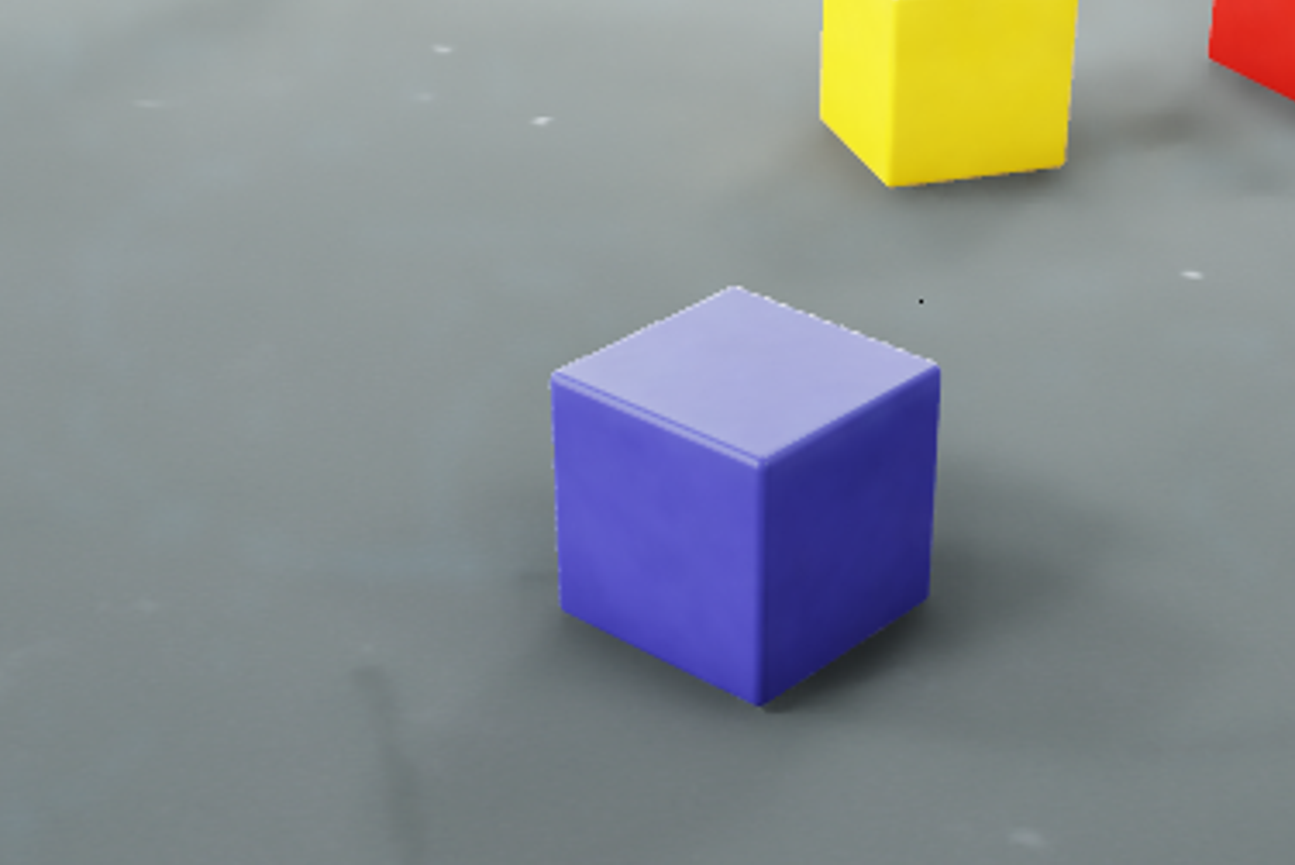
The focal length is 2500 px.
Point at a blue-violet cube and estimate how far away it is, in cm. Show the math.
Pixel: (693, 473)
Opposite edges: (555, 496), (933, 496)
Span in pixels = 933 - 555 = 378 px
True span ≈ 4.1 cm
Depth = focal length · true span / span in pixels = 2500 · 4.1 / 378 = 27.1 cm
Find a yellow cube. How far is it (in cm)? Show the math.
Pixel: (935, 91)
Opposite edges: (824, 53), (1073, 53)
Span in pixels = 1073 - 824 = 249 px
True span ≈ 4.0 cm
Depth = focal length · true span / span in pixels = 2500 · 4.0 / 249 = 40.2 cm
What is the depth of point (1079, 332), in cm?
34.1
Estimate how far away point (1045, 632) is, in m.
0.28
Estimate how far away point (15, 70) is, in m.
0.41
